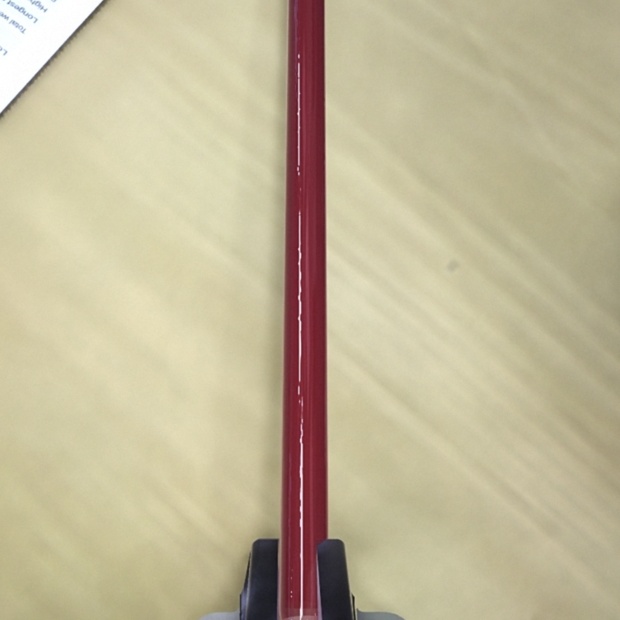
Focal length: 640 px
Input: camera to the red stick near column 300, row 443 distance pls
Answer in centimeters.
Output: 16.2 centimeters
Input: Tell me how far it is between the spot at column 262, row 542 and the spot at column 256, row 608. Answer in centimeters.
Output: 2.5 centimeters
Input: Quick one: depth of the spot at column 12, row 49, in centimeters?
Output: 21.4 centimeters
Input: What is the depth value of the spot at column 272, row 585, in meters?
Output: 0.141 meters
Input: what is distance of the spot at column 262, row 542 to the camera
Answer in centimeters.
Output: 15.9 centimeters
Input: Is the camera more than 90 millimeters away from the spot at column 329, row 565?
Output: yes
